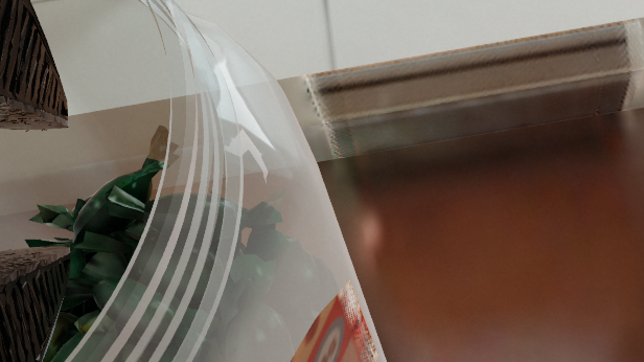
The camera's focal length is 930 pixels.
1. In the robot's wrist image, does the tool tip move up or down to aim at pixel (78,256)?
down
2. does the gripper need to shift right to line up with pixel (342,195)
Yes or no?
Yes
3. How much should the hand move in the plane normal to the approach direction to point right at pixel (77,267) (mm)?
left: 18; down: 23
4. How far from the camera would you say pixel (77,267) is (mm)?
252
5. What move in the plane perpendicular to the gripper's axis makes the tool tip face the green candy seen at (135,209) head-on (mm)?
right: 2; down: 6
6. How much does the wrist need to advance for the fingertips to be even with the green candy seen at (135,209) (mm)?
44
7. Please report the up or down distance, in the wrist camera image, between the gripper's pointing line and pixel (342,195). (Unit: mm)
down: 5
